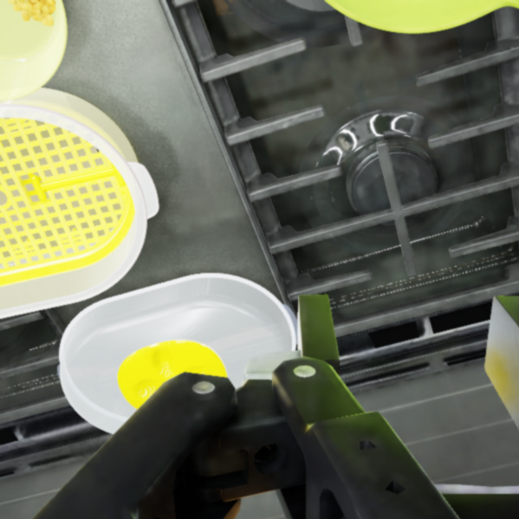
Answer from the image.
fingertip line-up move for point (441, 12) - right by 7.2 cm / up by 8.2 cm
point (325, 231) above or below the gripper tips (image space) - above
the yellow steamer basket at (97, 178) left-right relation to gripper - left
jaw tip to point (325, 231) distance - 43.6 cm
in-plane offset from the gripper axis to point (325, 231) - right by 0.8 cm / down by 10.2 cm
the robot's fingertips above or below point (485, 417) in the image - above
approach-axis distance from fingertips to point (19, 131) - 37.0 cm
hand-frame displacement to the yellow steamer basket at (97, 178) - left by 18.6 cm / down by 4.5 cm / forward by 38.8 cm
